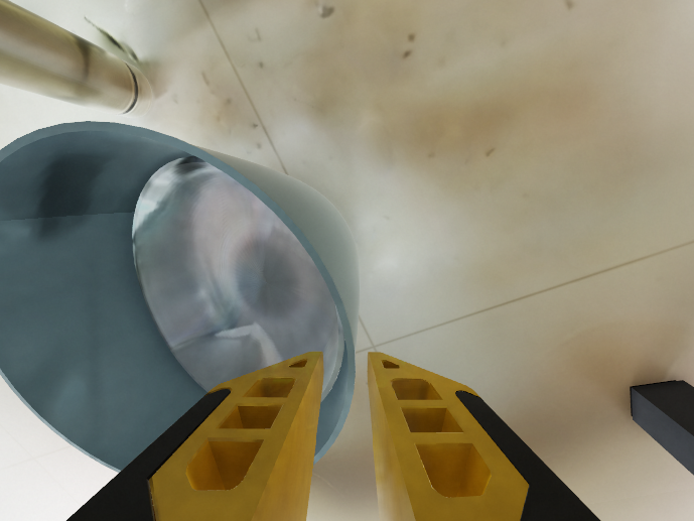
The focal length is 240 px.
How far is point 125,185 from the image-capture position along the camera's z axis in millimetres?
138

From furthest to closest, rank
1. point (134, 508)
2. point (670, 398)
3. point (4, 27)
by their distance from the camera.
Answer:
point (670, 398)
point (4, 27)
point (134, 508)

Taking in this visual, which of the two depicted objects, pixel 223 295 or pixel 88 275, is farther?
pixel 223 295

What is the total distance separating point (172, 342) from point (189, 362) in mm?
21

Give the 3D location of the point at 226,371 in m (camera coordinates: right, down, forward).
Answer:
(-0.095, 0.088, 0.192)

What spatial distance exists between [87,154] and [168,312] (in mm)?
129

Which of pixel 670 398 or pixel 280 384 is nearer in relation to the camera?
pixel 280 384

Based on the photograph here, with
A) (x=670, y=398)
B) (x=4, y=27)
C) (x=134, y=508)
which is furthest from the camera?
(x=670, y=398)

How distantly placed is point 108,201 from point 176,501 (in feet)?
0.552

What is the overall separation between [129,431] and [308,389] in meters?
0.158

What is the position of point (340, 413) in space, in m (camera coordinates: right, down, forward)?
(-0.002, 0.064, 0.101)

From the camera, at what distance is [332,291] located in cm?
8.4

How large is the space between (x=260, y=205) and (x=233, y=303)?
96mm

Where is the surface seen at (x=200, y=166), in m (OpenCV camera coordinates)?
(-0.078, -0.051, 0.128)

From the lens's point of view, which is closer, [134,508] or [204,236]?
[134,508]

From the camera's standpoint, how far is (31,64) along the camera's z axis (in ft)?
0.457

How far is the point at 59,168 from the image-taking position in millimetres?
103

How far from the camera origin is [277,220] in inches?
6.09

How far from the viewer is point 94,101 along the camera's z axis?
0.176 meters

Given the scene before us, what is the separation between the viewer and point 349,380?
0.311 feet

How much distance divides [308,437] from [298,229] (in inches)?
2.46

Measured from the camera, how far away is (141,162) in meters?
0.124

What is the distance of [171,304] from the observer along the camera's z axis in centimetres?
19.3
